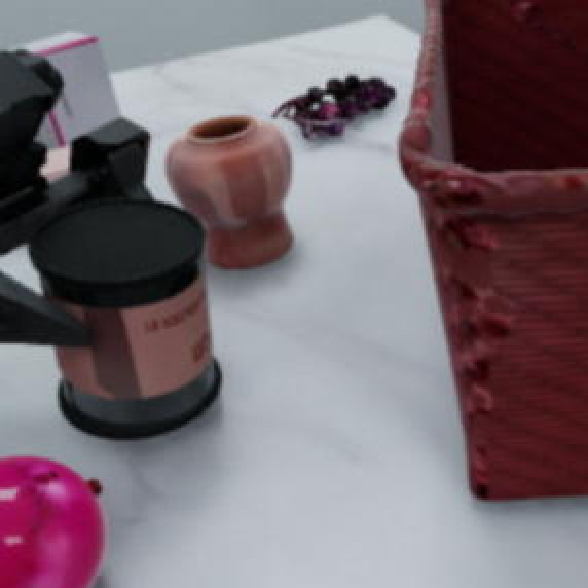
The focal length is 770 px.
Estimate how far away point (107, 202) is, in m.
0.42
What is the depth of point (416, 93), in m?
0.35
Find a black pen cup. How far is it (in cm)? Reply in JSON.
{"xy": [116, 288], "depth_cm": 36.2}
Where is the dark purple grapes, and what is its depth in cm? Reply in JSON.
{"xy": [352, 89], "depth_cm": 86.4}
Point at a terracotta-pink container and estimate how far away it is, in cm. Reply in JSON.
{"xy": [247, 159], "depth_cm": 54.4}
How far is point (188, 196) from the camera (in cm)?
55.5
